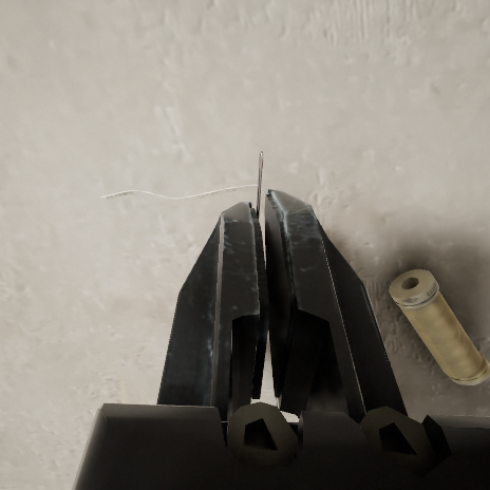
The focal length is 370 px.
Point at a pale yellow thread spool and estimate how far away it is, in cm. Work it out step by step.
Location: (413, 289)
Endpoints: (403, 273), (477, 384)
Span in pixels = √((477 - 403)² + (384 - 273)²) = 133 px
Real span ≈ 5.4 cm
Distance = focal length × real span / span in pixels = 370 × 5.4 / 133 = 15.0 cm
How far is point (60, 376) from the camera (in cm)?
19.3
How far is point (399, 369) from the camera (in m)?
0.18
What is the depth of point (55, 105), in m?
0.14
